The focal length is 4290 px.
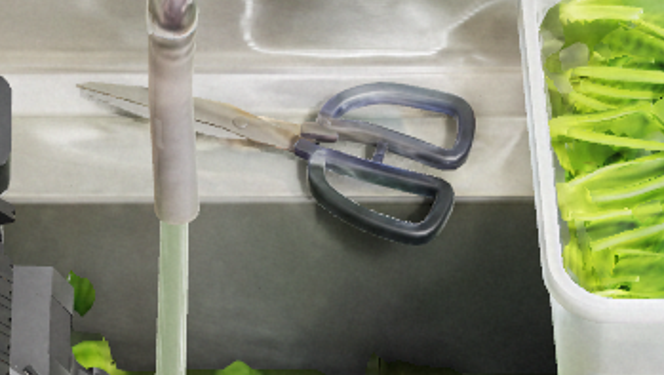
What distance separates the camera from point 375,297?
2.091 meters

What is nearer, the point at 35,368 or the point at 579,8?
the point at 35,368

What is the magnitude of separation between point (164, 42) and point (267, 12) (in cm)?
25.0

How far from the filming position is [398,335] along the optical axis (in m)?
2.114

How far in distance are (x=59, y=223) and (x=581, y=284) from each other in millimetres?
257

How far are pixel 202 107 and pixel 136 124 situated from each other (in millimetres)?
34

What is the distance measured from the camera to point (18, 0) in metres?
2.030

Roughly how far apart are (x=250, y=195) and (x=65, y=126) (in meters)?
0.097

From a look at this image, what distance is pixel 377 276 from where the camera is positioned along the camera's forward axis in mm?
2078

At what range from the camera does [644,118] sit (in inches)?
77.29

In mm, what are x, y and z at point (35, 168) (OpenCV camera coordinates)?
(-141, -9, 2035)

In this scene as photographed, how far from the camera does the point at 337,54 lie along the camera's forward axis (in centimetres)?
207.2

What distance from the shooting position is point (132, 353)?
211.4 centimetres

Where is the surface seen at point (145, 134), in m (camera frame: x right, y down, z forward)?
(-0.089, -0.026, 2.053)

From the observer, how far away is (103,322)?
209.4 centimetres
